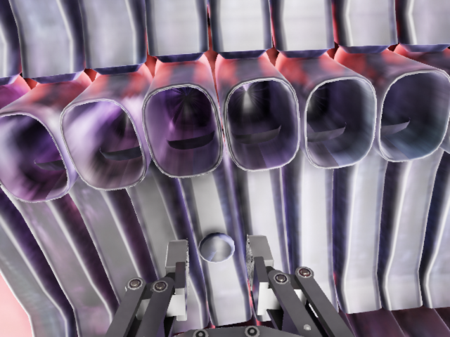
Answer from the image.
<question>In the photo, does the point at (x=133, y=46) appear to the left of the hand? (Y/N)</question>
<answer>Y</answer>
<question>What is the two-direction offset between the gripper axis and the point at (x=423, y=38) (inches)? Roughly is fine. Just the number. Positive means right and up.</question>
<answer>[3, 4]</answer>
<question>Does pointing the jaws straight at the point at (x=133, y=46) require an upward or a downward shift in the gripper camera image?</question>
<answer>up</answer>
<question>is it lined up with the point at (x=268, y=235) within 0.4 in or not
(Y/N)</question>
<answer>N</answer>
